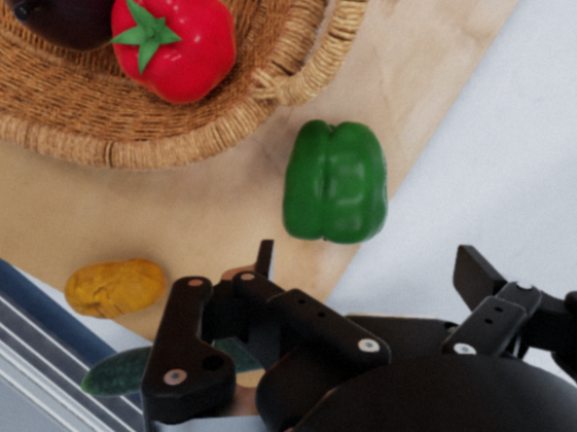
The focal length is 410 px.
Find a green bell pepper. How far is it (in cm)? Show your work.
Location: (327, 164)
Endpoints: (332, 242), (339, 123)
Span in pixels = sqrt((339 - 332)^2 + (242 - 123)^2) = 119 px
Actual span ≈ 7.9 cm
Depth = focal length * actual span / span in pixels = 410 * 7.9 / 119 = 27.2 cm
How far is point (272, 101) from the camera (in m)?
0.235
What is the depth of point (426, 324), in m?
0.131
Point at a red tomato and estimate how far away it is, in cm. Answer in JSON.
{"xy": [171, 31], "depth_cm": 24.7}
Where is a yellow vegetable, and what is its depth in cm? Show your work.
Location: (91, 292)
Endpoints: (63, 295), (166, 283)
Span in pixels = sqrt((166 - 63)^2 + (295 - 283)^2) = 104 px
Actual span ≈ 8.7 cm
Depth = focal length * actual span / span in pixels = 410 * 8.7 / 104 = 34.3 cm
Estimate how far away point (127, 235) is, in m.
0.387
